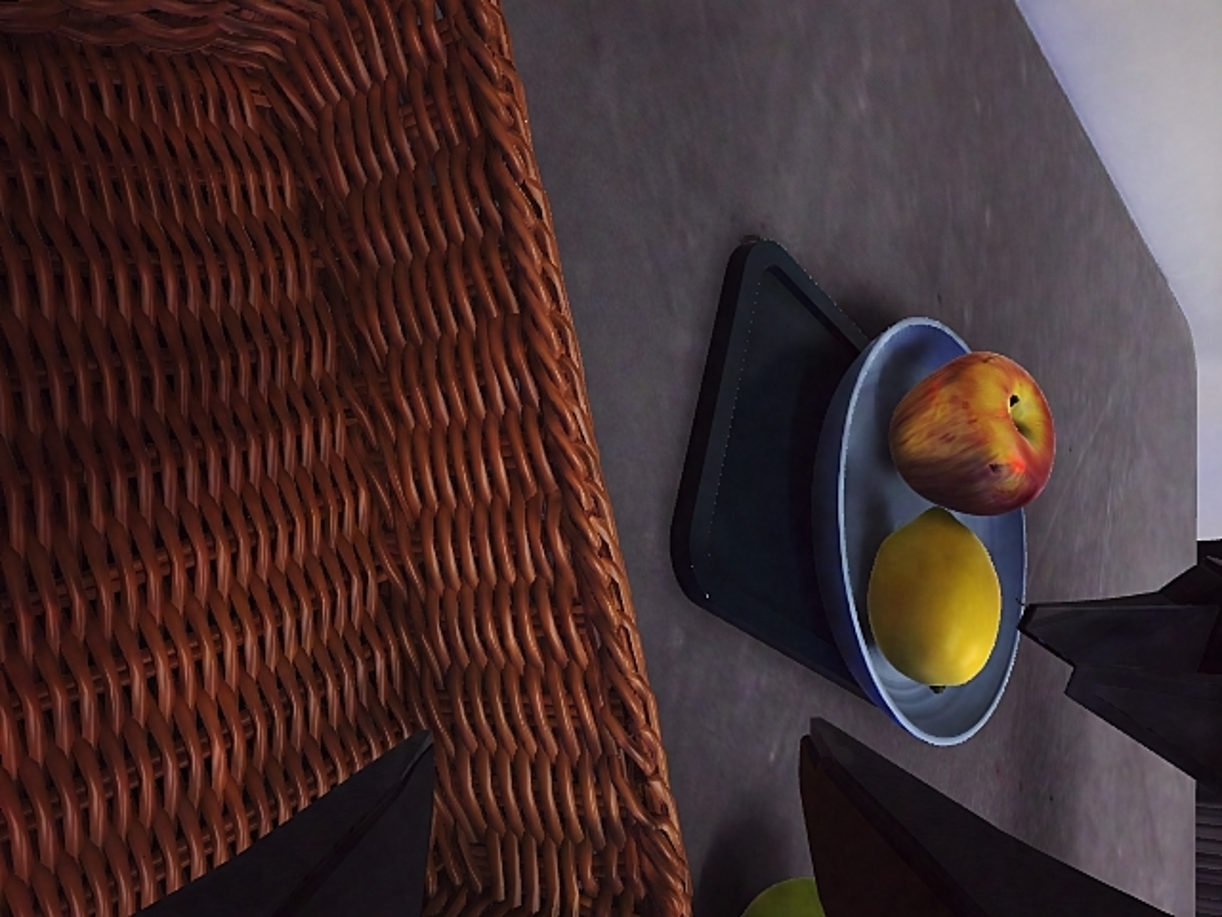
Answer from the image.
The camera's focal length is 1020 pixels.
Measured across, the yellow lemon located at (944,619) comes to 6.0 cm.
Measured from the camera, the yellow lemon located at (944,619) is 42.6 cm away.
